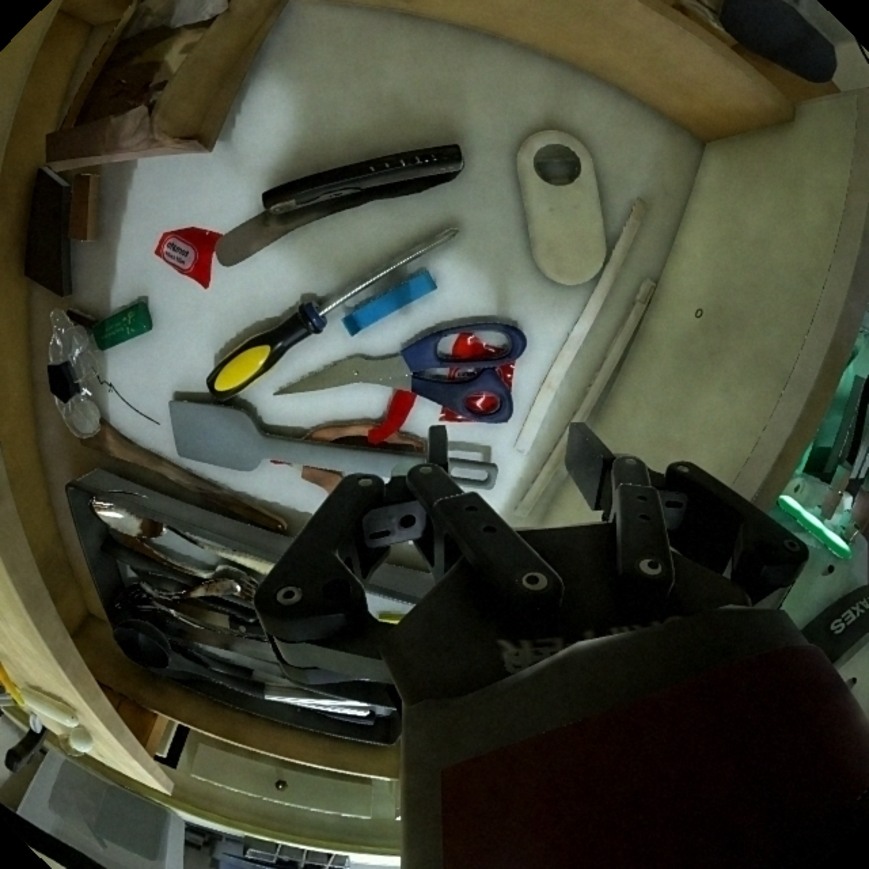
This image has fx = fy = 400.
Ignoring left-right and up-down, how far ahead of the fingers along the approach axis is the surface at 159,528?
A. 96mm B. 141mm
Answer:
A. 96mm
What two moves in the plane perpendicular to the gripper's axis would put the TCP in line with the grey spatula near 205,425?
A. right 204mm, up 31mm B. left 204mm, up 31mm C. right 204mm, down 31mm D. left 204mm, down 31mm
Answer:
D. left 204mm, down 31mm
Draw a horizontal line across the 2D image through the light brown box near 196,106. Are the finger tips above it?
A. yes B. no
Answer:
B. no
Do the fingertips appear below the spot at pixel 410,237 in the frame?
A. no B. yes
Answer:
B. yes
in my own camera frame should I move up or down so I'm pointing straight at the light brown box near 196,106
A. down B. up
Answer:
B. up
